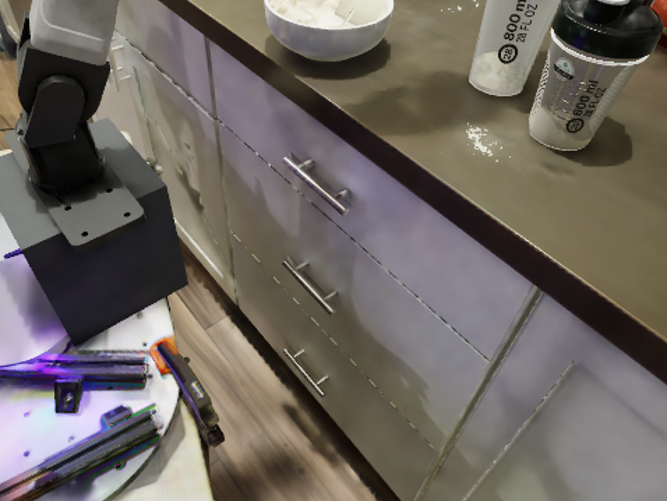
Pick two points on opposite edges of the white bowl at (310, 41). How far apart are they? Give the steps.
Real span: about 15.2 cm
Opposite edges: (266, 17), (390, 17)
Span in the image = 390 - 266 = 124 px
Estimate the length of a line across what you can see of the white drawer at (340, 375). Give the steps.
Real span: about 59.5 cm
Opposite edges: (233, 249), (427, 478)
Span in the image = sqrt((427 - 233)^2 + (478 - 249)^2) = 300 px
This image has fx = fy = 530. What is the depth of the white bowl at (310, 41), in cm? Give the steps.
Distance = focal length * real span / span in the image = 530 * 15.2 / 124 = 65.0 cm
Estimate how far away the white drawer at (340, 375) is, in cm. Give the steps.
Distance = focal length * real span / span in the image = 530 * 59.5 / 300 = 105.1 cm
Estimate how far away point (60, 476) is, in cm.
46.9
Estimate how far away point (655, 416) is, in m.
0.472
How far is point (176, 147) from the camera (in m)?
1.208
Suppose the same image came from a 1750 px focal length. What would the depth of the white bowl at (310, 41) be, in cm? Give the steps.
Distance = focal length * real span / span in the image = 1750 * 15.2 / 124 = 214.5 cm
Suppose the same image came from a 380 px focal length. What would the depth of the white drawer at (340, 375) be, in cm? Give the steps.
Distance = focal length * real span / span in the image = 380 * 59.5 / 300 = 75.4 cm
